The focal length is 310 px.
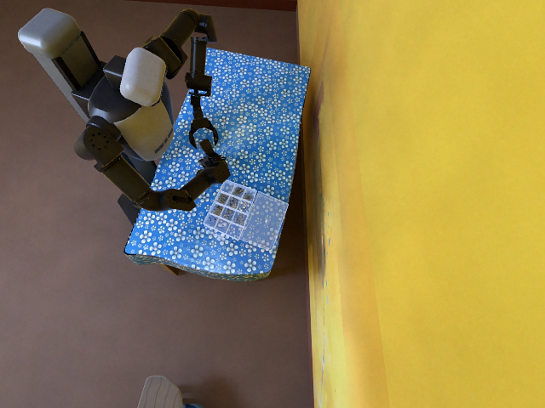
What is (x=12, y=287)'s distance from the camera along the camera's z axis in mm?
2014

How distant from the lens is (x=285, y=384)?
6.192 feet

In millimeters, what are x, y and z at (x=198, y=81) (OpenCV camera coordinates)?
(-356, -596, 1477)

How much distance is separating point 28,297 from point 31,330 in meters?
0.217

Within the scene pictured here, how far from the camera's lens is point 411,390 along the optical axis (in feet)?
2.289

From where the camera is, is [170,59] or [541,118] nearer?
[541,118]

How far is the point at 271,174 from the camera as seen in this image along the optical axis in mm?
1658

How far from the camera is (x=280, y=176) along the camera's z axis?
1.657 meters

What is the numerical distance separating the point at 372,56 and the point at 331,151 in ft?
1.847

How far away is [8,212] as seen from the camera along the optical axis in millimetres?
2219

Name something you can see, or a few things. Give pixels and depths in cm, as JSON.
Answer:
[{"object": "clear organizer box", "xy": [255, 228], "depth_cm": 151.0}]

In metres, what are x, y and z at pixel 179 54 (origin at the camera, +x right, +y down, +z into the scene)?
(-0.374, -0.600, 1.225)

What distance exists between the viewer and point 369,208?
995 millimetres

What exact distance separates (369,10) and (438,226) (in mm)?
837

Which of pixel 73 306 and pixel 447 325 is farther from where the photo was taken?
pixel 73 306

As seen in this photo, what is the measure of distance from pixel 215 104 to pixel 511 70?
62.65 inches

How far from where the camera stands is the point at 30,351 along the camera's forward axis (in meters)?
1.873

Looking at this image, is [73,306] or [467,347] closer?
[467,347]
